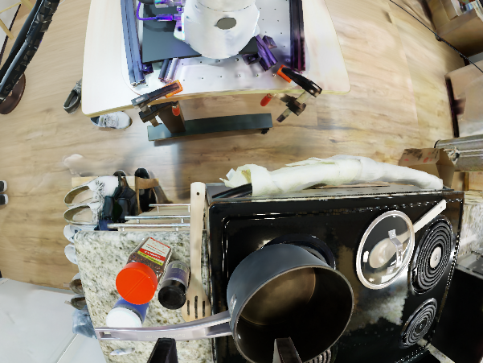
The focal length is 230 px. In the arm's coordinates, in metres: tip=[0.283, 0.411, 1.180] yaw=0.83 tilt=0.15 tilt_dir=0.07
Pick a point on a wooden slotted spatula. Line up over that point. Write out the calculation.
Wooden slotted spatula: at (194, 228)
Spot straight below the gripper: (204, 191)
Offset right in the picture ≈ -0.023 m
Offset up in the picture ≈ -0.014 m
Picture right, in the arm's axes = (cos(yaw), sin(yaw)) = (cos(0.83), sin(0.83)) = (0.675, 0.738)
Picture up, in the arm's axes = (-sin(yaw), cos(yaw)) = (-0.738, 0.675)
Move = offset right * picture right + offset up * picture up = -0.023 * (0.675, 0.738) + (-0.014) * (-0.738, 0.675) = (-0.005, -0.026) m
Target = tip + move = (0.283, 0.411) + (-0.005, -0.026) = (0.278, 0.385) m
Distance to move = sqrt((-0.005)^2 + (-0.026)^2) = 0.026 m
Lined up before moving (within 0.02 m)? 0.026 >= 0.02, so no
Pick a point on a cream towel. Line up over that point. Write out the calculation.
Cream towel: at (324, 168)
Spot straight below the gripper: (204, 191)
Offset right in the picture ≈ 0.239 m
Offset up in the picture ≈ 0.097 m
Picture right, in the arm's axes = (cos(yaw), sin(yaw)) = (cos(0.83), sin(0.83)) = (0.675, 0.738)
Picture up, in the arm's axes = (-sin(yaw), cos(yaw)) = (-0.738, 0.675)
Move = offset right * picture right + offset up * picture up = 0.239 * (0.675, 0.738) + 0.097 * (-0.738, 0.675) = (0.090, 0.242) m
Target = tip + move = (0.283, 0.411) + (0.090, 0.242) = (0.373, 0.653) m
Distance to move = sqrt(0.090^2 + 0.242^2) = 0.258 m
Lined up before moving (within 0.02 m)? 0.258 >= 0.02, so no
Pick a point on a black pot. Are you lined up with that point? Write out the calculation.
Black pot: at (255, 315)
Spot straight below the gripper: (204, 191)
Offset right in the picture ≈ 0.079 m
Offset up in the picture ≈ -0.163 m
Picture right, in the arm's axes = (cos(yaw), sin(yaw)) = (cos(0.83), sin(0.83)) = (0.675, 0.738)
Picture up, in the arm's axes = (-sin(yaw), cos(yaw)) = (-0.738, 0.675)
Move = offset right * picture right + offset up * picture up = 0.079 * (0.675, 0.738) + (-0.163) * (-0.738, 0.675) = (0.174, -0.052) m
Target = tip + move = (0.283, 0.411) + (0.174, -0.052) = (0.457, 0.359) m
Distance to move = sqrt(0.174^2 + (-0.052)^2) = 0.182 m
Lined up (within 0.02 m)? 0.182 >= 0.02, so no
